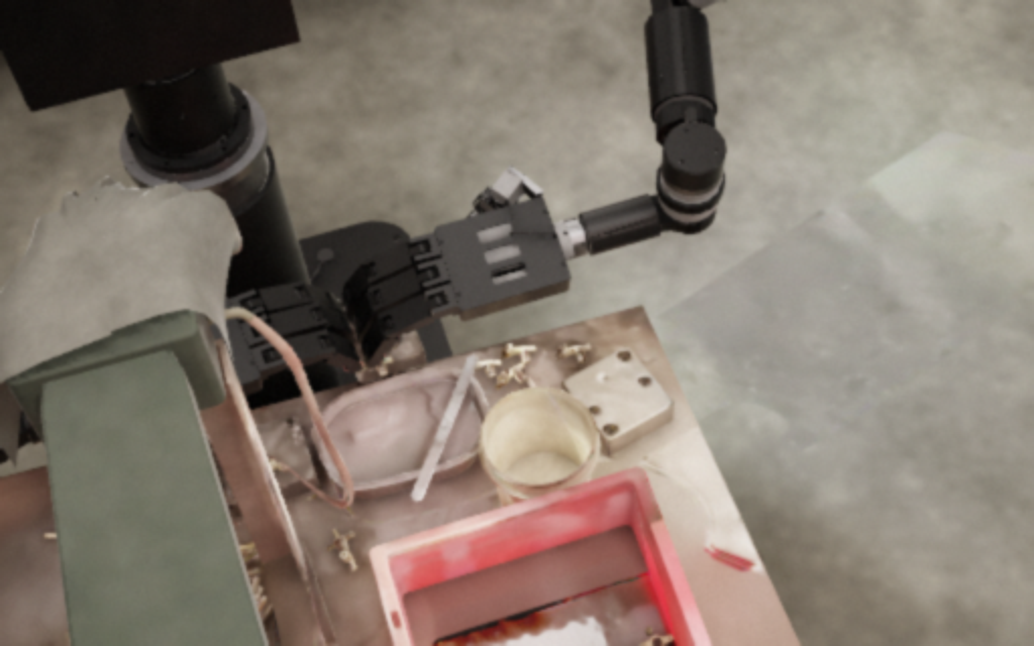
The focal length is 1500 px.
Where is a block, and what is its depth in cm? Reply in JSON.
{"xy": [631, 388], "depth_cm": 175.1}
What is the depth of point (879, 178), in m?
3.021
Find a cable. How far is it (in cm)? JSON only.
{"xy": [293, 360], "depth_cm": 142.1}
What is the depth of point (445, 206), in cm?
305.3
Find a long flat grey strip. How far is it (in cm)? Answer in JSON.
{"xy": [469, 370], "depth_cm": 176.4}
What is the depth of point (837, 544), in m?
2.551
